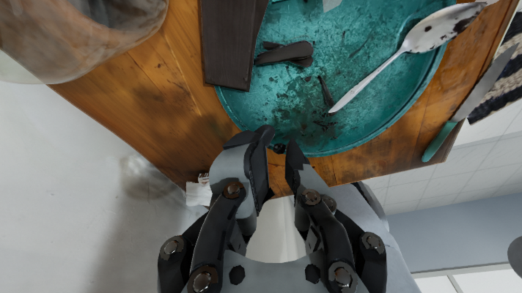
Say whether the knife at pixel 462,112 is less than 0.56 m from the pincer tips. Yep.
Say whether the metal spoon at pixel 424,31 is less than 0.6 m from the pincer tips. Yep.
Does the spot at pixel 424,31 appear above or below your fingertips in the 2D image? Above.
